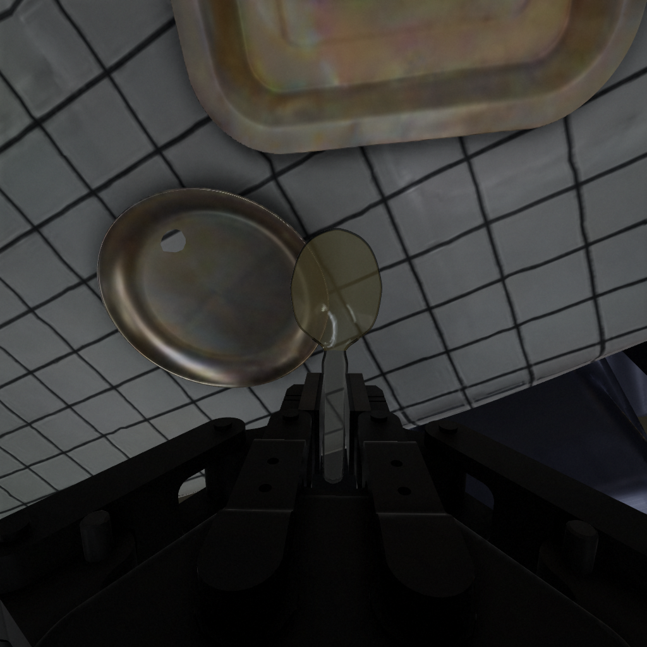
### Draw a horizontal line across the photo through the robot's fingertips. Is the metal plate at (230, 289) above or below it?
Above.

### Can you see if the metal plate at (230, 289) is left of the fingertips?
Yes.

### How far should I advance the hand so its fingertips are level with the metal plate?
10.3 centimeters.

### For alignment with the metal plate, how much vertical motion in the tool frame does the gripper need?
3.0 centimeters up.

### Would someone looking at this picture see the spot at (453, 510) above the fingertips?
No.

